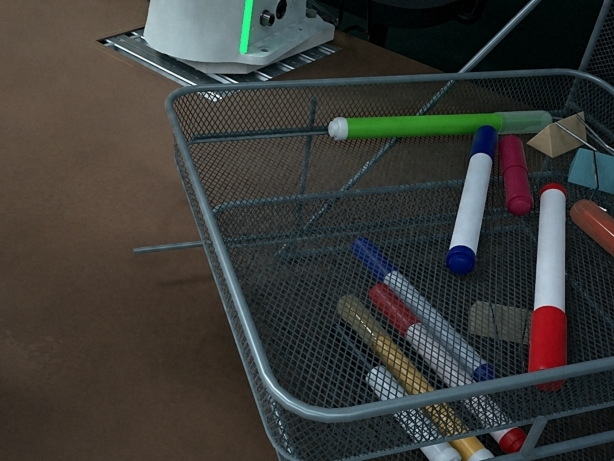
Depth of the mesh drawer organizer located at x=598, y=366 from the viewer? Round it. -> 27cm
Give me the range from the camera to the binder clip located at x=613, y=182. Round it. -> 44cm
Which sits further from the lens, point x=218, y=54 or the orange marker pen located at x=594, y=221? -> point x=218, y=54
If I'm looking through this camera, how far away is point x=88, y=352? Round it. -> 44cm
